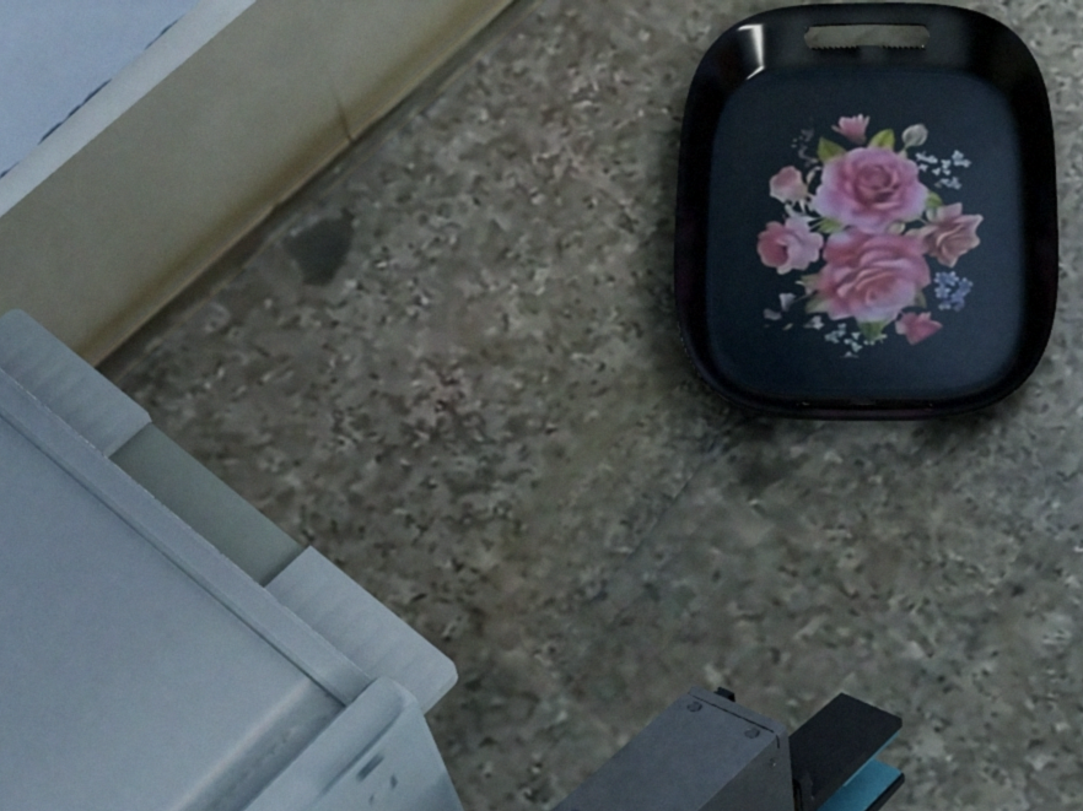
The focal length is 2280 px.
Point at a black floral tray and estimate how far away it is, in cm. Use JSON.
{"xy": [866, 237], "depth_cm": 128.3}
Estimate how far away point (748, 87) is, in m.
1.33
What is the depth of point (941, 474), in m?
1.22
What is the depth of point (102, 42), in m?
0.57
